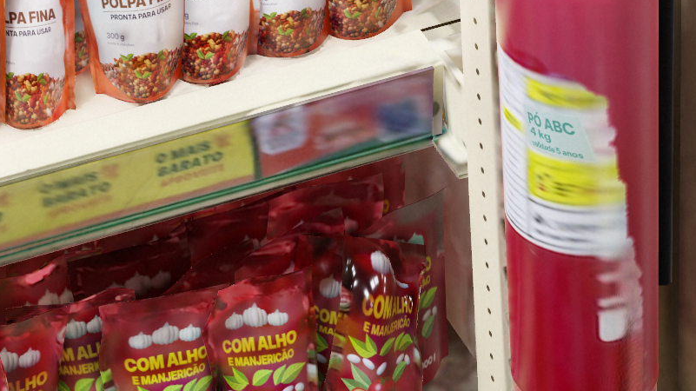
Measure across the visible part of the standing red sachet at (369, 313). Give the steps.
Physical span ≈ 6.7 cm
Opposite edges: (339, 310), (417, 320)
Span in the image = √((417 − 339)² + (320 − 310)²) = 79 px
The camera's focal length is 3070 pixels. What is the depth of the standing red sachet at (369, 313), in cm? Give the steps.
Depth = focal length × physical span / span in the image = 3070 × 6.7 / 79 = 260.4 cm
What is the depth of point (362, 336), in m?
2.60
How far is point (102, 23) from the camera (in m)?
2.45
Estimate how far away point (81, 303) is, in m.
2.58
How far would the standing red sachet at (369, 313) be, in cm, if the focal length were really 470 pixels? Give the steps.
Depth = focal length × physical span / span in the image = 470 × 6.7 / 79 = 39.9 cm
